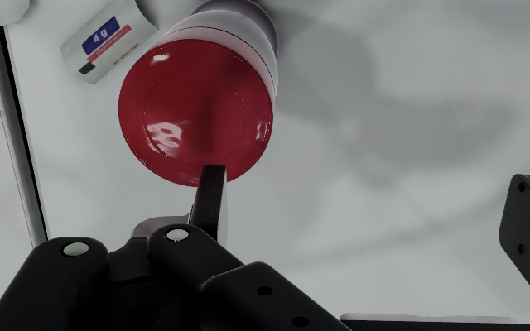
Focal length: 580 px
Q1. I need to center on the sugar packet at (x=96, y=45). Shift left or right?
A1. Left.

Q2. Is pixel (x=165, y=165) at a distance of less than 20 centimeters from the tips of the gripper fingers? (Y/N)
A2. Y.

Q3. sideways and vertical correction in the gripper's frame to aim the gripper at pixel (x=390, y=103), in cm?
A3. 3.7 centimeters right / 1.6 centimeters down.

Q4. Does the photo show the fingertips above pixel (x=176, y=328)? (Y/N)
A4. Y.

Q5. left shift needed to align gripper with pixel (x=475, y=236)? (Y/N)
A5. N.

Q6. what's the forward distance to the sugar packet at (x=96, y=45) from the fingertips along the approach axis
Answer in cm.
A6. 13.1 centimeters.

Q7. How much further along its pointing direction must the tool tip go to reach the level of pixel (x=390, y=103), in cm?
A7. 13.6 centimeters.

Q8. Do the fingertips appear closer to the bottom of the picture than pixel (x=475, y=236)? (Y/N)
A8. N.

